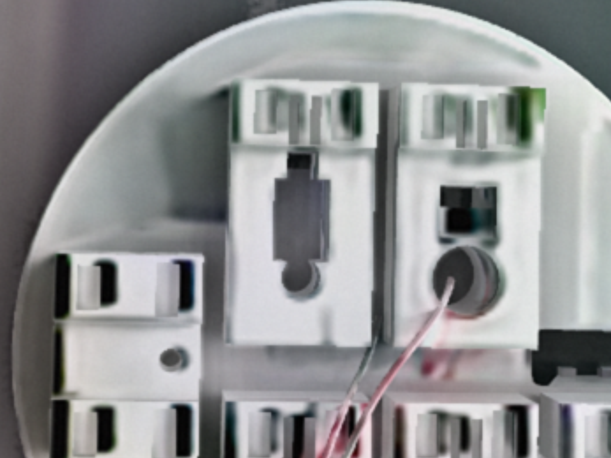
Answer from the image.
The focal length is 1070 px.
What's the depth to the round housing at [393, 398], in inches? Round it.
6
Is pixel [13, 140] less than 10 inches out from the lens? Write 1 for yes and 0 for no.
1
At what distance from the camera does pixel [256, 316] appear, in inches? Round it.
6
Need depth of pixel [566, 203] from the camera. Give it in inches. Round it.
6
Looking at this photo, what's the depth of pixel [198, 189], in inches? Round it.
6
